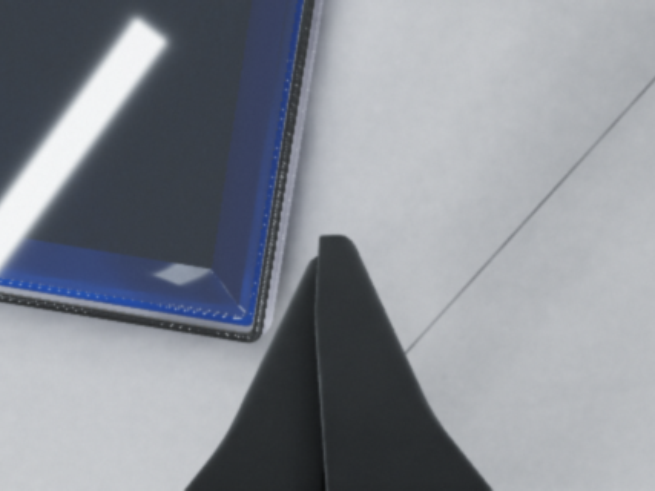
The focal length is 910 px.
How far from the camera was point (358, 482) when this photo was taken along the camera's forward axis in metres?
0.056

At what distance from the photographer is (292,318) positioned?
8.1cm

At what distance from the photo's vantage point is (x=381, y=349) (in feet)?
0.232

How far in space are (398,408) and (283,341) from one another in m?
0.017

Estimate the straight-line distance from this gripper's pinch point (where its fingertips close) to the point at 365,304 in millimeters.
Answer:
22

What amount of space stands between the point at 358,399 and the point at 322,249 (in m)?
0.027

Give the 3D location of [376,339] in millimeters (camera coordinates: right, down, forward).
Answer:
(4, 7, 72)

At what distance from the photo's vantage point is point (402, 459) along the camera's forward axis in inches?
2.27

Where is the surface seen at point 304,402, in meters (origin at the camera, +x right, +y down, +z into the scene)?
(-0.002, 0.012, 0.069)

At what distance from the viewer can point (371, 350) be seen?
70mm

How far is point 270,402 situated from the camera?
0.069m

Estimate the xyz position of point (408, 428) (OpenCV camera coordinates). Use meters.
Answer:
(0.005, 0.012, 0.061)

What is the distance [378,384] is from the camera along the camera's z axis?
0.066 m

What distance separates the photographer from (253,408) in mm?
68

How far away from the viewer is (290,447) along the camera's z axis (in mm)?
63

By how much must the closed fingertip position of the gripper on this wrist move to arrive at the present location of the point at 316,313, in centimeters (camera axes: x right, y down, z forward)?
(-0.1, 0.1, -2.3)
